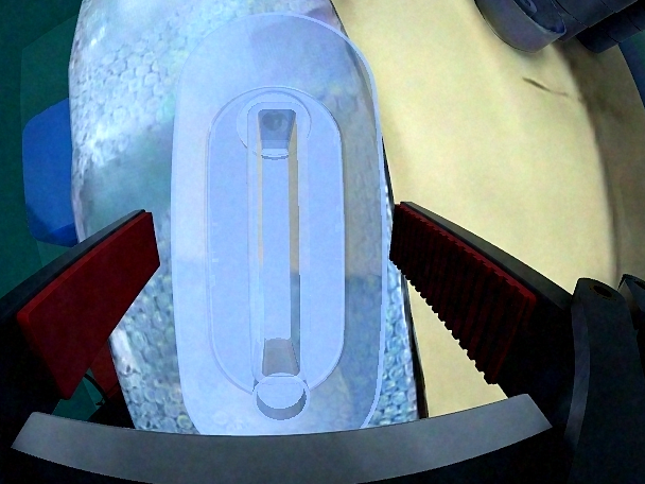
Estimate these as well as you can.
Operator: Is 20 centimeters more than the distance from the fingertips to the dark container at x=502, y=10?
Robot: Nope.
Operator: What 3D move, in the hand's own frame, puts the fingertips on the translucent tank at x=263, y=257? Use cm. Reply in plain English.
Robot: To get to the translucent tank at x=263, y=257: 0.5 centimeters left, 2.2 centimeters down and 1.8 centimeters forward.
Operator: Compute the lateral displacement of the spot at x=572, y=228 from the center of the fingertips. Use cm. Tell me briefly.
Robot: 26.3 centimeters right, roughly.
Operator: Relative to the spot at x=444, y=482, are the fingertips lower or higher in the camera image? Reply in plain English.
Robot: The fingertips are higher in the camera image.
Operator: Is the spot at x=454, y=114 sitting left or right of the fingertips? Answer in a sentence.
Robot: I'd say right.
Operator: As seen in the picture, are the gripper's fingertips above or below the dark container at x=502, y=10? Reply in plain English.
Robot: The gripper's fingertips appear below the dark container at x=502, y=10 in the picture.
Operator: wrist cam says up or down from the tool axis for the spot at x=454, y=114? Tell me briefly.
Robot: In the picture, up.
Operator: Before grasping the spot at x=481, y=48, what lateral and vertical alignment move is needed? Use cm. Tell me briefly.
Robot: 17.5 centimeters right and 13.1 centimeters up.
